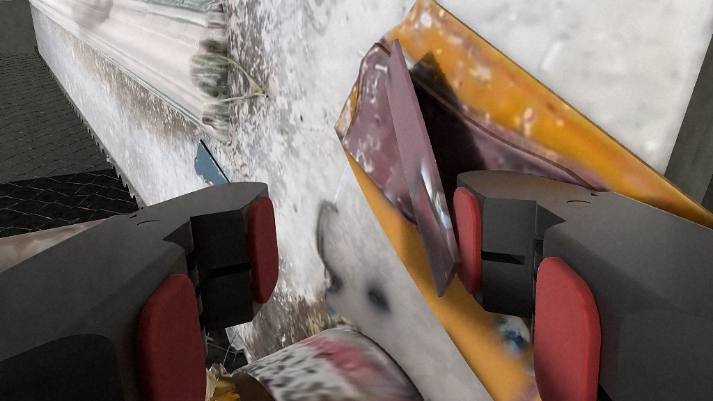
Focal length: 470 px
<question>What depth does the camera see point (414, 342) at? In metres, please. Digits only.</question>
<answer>0.276</answer>
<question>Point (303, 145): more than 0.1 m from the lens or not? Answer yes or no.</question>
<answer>yes</answer>
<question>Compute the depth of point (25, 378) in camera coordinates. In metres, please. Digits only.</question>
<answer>0.065</answer>
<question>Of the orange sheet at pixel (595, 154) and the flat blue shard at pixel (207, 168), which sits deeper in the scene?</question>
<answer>flat blue shard</answer>
